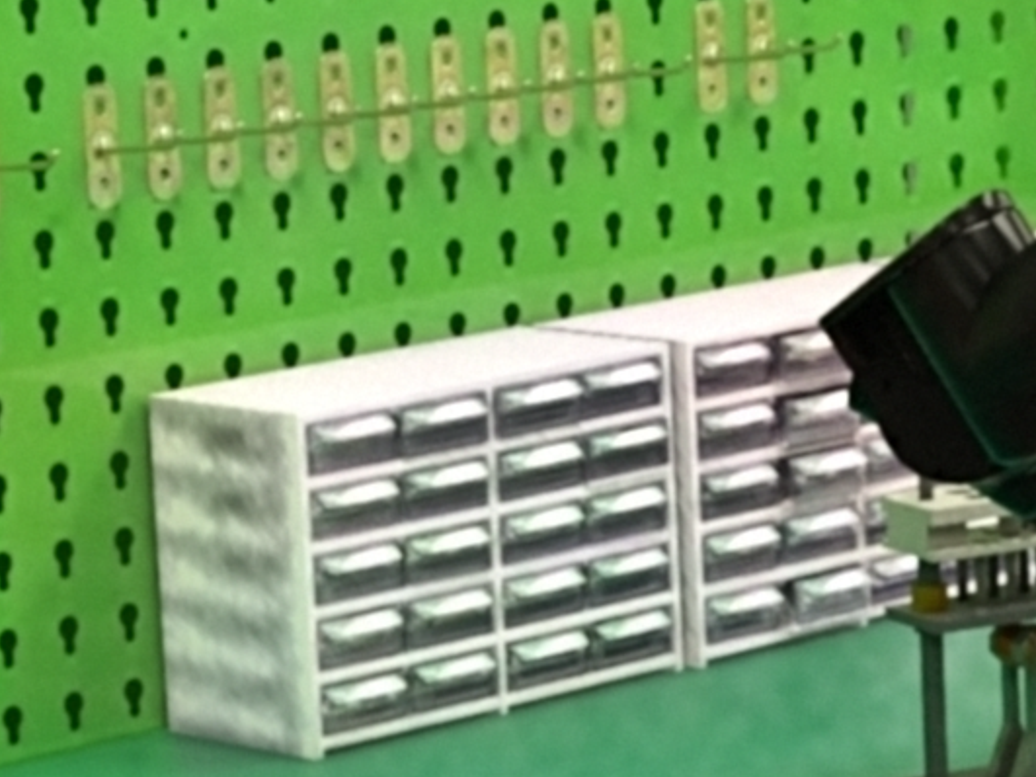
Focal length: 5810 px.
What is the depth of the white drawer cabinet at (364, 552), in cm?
395.5
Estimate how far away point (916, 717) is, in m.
3.71
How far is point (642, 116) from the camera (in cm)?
403.8
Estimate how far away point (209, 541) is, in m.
3.73
